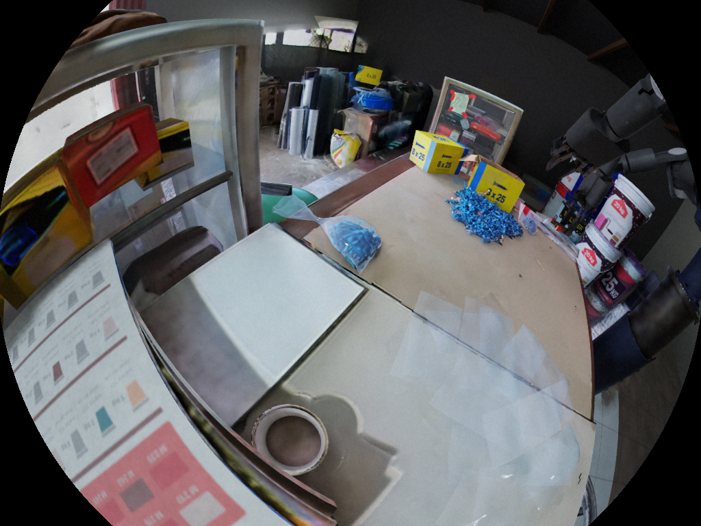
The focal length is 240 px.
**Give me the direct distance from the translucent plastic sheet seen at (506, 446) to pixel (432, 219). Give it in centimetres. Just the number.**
42.5

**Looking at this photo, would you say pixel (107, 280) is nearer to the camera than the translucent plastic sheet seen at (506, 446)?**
Yes

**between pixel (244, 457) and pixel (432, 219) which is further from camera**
pixel (432, 219)

